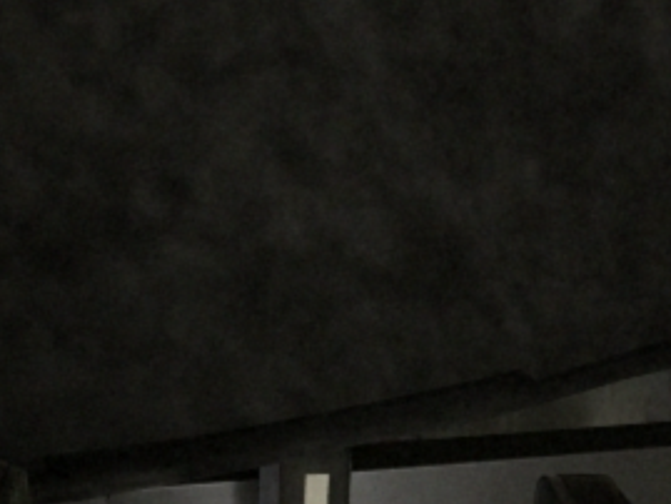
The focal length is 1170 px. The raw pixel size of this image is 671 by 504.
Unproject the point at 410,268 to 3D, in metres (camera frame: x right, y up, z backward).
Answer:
(0.014, -0.003, -0.228)

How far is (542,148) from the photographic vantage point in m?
0.23

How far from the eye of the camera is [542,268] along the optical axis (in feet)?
0.77

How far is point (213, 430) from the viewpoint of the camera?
22.6cm

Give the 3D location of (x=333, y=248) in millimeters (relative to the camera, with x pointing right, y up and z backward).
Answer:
(-1, 1, -223)

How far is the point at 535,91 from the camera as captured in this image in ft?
0.74

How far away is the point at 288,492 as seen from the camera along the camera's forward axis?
0.28 metres

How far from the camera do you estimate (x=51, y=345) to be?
215mm

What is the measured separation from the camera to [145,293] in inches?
8.55

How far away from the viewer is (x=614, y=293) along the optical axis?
23.9cm

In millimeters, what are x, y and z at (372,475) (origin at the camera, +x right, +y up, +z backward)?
(11, -64, -334)

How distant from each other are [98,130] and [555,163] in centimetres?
8.7

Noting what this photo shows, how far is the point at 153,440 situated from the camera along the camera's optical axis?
0.22 metres
